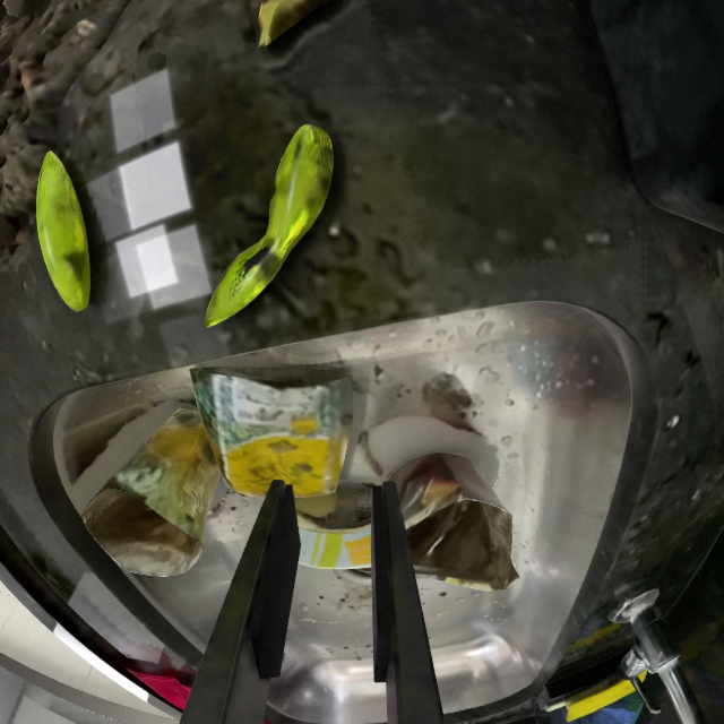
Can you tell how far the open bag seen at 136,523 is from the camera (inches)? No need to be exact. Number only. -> 8
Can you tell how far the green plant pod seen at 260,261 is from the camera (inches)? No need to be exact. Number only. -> 4
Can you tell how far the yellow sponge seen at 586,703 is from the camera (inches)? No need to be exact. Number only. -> 9
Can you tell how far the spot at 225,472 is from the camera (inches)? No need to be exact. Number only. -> 10
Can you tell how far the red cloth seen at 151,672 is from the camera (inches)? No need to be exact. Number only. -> 8
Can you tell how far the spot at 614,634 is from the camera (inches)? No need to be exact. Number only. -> 9
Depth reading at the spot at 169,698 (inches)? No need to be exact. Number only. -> 9
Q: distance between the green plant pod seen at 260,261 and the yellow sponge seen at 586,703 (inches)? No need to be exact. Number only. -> 21
